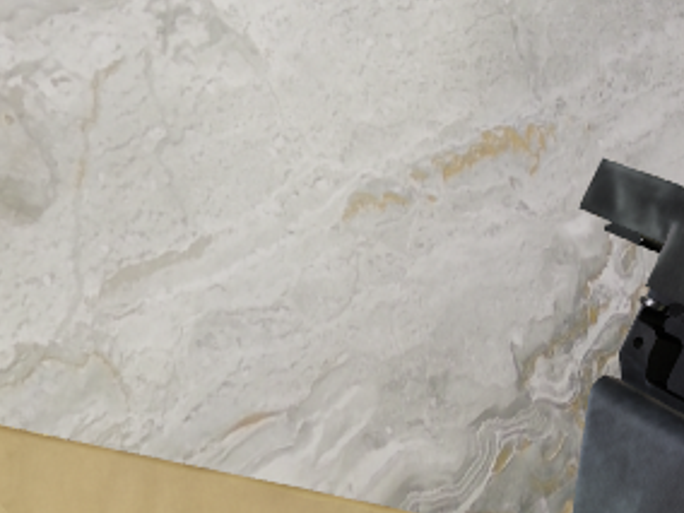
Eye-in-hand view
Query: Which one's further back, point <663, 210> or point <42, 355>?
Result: Point <42, 355>
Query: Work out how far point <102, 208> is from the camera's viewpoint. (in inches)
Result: ~16.0 inches
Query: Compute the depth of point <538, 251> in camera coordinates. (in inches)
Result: ~21.2 inches
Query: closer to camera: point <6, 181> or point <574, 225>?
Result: Point <6, 181>
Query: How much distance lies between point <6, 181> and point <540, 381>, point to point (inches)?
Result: ~9.0 inches
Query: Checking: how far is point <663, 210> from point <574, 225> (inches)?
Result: ~12.8 inches
